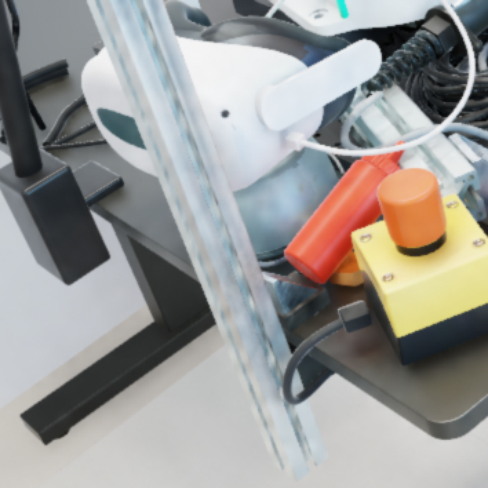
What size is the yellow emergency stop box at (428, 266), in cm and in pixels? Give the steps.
Real size ≈ 11.3 cm
Edges: (391, 173), (460, 344)
Apparent size = √((460 − 391)² + (344 − 173)²) = 184 px
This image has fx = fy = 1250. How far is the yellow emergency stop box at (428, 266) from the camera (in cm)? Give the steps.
Distance from the camera = focal length × real size / apparent size = 1250 × 11.3 / 184 = 76.8 cm
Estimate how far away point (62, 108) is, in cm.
114.3
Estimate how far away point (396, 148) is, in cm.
81.0
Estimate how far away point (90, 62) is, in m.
0.871
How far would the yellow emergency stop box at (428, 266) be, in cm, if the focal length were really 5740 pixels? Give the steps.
Distance from the camera = focal length × real size / apparent size = 5740 × 11.3 / 184 = 352.5 cm
